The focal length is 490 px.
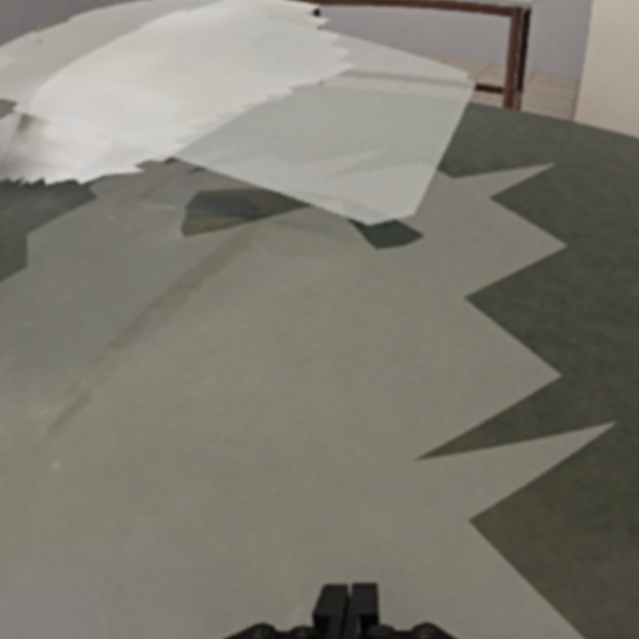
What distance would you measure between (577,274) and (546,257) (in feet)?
0.068

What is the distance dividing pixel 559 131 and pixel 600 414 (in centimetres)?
33.0

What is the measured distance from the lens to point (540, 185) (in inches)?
12.29

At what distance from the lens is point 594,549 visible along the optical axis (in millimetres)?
130

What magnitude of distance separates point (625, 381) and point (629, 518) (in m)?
0.067

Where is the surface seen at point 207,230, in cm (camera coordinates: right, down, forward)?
(-7.1, -5.6, 29.9)

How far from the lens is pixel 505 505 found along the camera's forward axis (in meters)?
0.149

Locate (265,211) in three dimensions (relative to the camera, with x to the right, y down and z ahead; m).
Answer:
(-0.036, -0.069, 0.309)

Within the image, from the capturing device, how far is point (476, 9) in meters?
1.467

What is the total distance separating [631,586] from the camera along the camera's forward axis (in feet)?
0.385

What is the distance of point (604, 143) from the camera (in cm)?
37.1

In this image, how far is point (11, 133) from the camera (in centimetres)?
46.5

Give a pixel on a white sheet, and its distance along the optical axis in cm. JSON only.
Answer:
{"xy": [172, 52], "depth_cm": 39.8}

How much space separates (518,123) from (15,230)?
0.457 m

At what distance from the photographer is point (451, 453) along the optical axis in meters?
0.168
